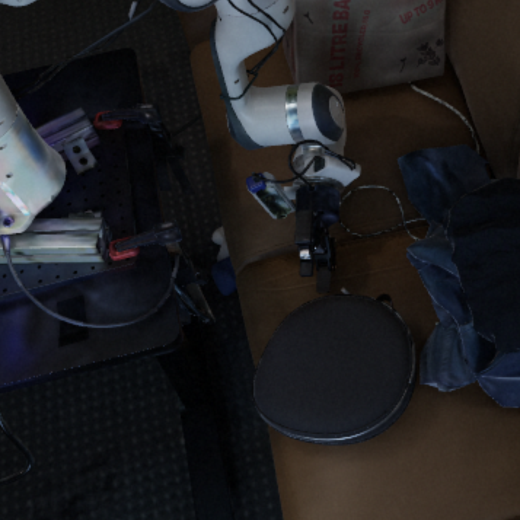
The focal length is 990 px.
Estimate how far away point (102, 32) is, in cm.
279.7
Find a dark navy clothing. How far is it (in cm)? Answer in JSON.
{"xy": [498, 268], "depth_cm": 138.5}
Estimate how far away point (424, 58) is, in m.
1.892
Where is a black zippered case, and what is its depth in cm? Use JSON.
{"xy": [367, 383], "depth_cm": 147.3}
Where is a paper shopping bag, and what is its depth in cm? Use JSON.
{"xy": [359, 48], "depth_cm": 183.5}
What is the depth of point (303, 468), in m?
1.534
